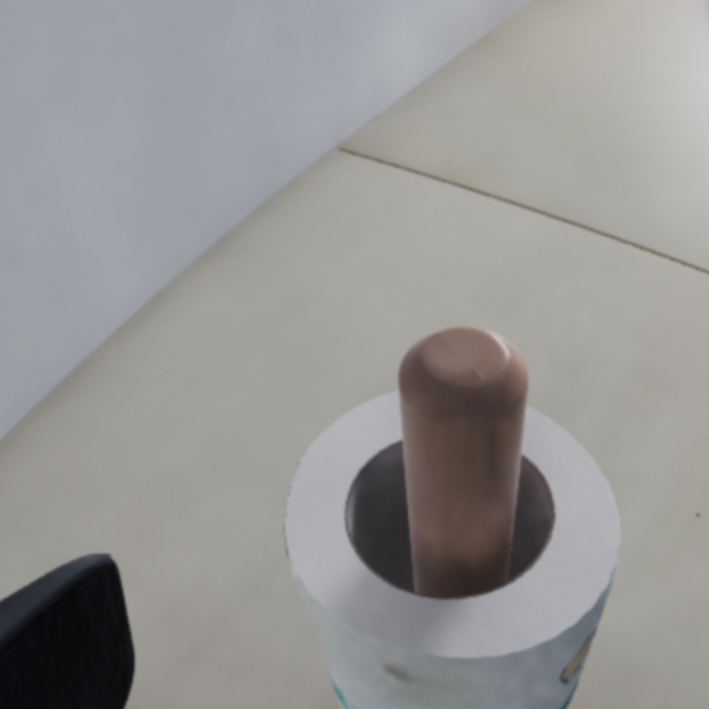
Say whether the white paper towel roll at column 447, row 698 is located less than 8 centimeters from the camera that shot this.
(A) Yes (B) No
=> (B) No
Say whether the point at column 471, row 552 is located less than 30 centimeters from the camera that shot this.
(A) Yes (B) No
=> (A) Yes
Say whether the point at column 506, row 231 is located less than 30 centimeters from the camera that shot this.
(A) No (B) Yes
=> (A) No
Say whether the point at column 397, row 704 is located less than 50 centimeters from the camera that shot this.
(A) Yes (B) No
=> (A) Yes
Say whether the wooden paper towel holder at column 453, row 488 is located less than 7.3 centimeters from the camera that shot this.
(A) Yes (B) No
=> (B) No
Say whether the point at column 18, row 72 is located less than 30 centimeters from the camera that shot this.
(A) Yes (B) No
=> (B) No
